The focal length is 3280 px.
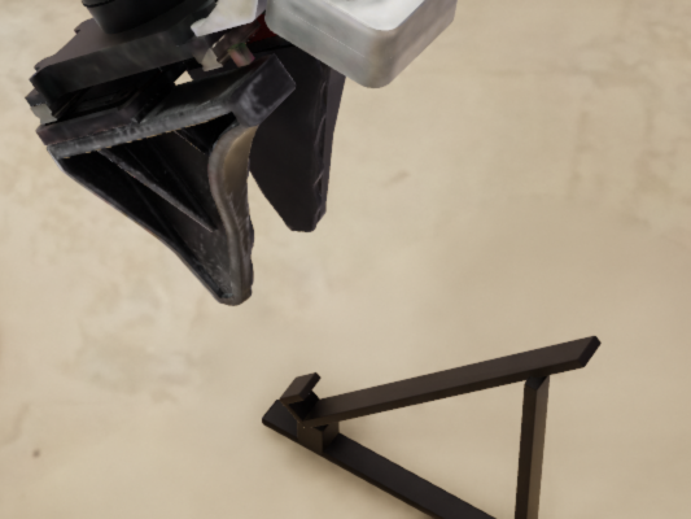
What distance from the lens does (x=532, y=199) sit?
123.4 cm

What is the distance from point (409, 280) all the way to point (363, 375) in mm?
45

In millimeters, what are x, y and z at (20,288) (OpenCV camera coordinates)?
(-120, 11, 1210)

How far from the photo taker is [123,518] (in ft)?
3.775

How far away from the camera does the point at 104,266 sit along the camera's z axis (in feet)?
3.988

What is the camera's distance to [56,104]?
0.989 metres

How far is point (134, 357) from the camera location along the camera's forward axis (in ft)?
3.909

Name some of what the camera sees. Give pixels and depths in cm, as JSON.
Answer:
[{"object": "black easel stand", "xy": [320, 427], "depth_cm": 115.1}]

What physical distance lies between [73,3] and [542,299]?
23.0 centimetres

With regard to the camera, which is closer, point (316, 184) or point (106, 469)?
point (316, 184)

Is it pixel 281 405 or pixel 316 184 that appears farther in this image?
pixel 281 405

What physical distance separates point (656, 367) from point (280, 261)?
145 millimetres

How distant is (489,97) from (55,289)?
0.610 feet

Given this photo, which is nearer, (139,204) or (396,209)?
(139,204)

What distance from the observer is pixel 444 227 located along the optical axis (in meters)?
1.226

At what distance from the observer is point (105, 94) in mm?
989

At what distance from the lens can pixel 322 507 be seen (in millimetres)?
1153

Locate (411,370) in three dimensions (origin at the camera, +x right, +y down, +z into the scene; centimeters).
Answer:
(2.4, 4.0, 118.8)
